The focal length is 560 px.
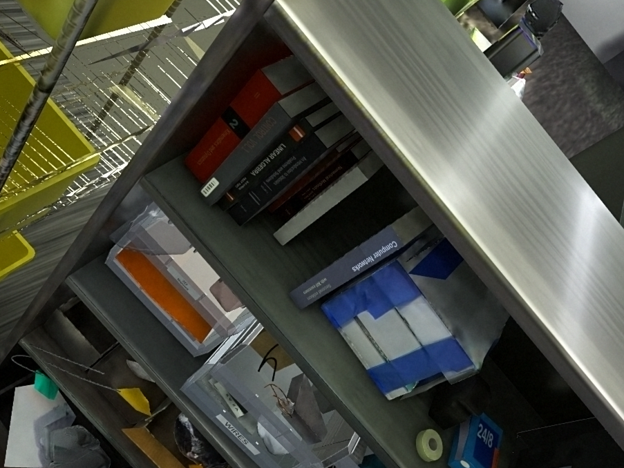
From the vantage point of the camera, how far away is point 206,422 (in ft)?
3.73

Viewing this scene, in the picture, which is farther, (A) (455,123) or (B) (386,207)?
(B) (386,207)

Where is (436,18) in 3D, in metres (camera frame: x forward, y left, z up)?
(0.821, -0.183, 0.316)

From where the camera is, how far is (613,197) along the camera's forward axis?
3.726 ft

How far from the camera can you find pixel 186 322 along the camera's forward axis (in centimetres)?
113.4

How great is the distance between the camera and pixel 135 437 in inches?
50.18

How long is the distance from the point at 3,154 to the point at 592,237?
1.00m

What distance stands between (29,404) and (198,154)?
1.01m

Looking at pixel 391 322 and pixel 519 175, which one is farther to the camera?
pixel 391 322

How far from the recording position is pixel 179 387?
3.720 ft

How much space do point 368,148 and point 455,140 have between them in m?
0.20

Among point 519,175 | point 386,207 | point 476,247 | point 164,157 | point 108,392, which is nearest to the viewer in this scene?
point 476,247

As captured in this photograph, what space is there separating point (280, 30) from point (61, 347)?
3.674 feet

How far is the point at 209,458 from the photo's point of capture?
1321 mm

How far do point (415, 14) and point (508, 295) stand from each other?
0.42 m

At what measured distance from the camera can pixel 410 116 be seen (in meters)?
0.65

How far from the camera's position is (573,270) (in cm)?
72.0

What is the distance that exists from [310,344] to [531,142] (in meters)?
0.46

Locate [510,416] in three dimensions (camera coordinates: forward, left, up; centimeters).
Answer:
(109.7, -38.9, -35.9)

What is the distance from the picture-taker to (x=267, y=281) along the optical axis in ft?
2.91

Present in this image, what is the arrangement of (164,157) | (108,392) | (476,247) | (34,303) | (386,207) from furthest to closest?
(108,392) > (34,303) > (386,207) > (164,157) > (476,247)

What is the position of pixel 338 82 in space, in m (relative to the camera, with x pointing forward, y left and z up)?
(0.599, -0.029, 0.162)

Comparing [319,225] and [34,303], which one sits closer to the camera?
[319,225]
